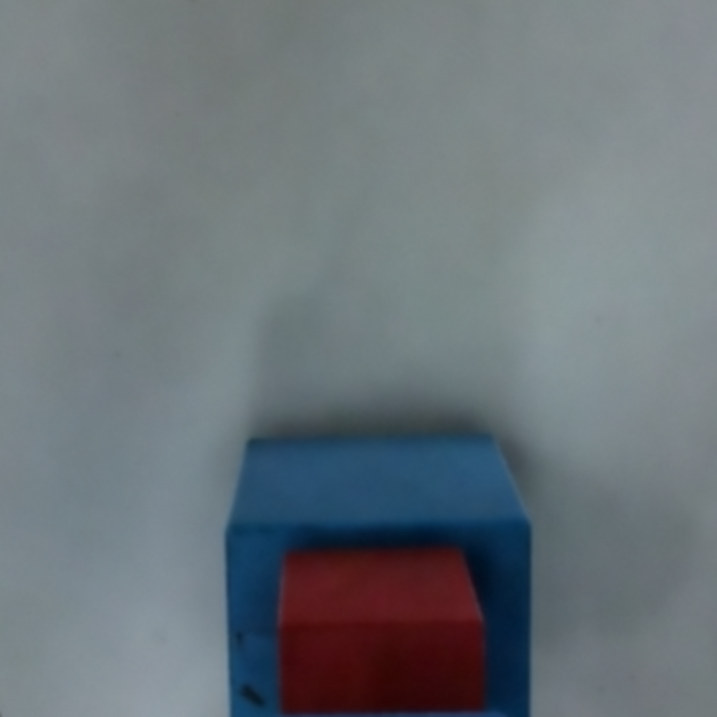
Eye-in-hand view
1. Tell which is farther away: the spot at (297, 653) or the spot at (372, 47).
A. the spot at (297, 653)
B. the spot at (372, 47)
B
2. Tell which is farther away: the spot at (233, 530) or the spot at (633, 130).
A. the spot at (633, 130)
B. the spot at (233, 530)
A
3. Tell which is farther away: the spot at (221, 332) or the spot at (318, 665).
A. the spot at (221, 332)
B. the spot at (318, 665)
A
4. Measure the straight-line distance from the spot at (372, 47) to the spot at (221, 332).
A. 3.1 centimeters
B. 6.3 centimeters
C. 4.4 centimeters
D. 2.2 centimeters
B
